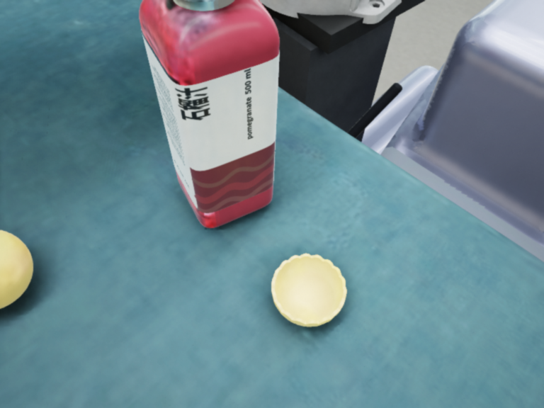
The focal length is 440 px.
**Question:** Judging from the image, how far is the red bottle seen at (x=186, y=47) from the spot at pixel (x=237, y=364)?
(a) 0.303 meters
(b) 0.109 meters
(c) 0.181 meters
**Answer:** (c) 0.181 meters

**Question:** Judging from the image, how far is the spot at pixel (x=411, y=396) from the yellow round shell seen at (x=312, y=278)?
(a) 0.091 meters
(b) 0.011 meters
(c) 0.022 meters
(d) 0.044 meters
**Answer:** (a) 0.091 meters

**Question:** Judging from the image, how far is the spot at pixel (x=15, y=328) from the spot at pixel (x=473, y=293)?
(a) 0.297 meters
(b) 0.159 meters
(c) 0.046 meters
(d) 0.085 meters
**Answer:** (a) 0.297 meters

